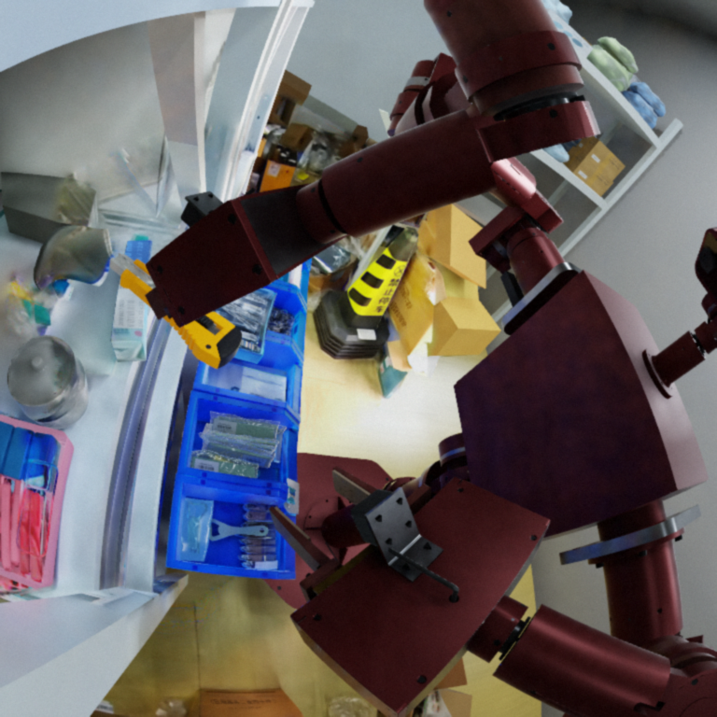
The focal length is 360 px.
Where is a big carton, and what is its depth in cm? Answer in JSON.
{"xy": [428, 291], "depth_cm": 150.3}
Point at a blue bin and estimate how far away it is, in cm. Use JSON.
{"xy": [197, 415], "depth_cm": 51.0}
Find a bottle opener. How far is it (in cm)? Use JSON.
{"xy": [231, 530], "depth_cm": 44.5}
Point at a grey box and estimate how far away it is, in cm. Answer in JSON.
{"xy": [67, 206], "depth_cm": 33.3}
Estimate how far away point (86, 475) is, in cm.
25.7
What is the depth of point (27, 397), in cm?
21.5
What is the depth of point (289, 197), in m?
0.182
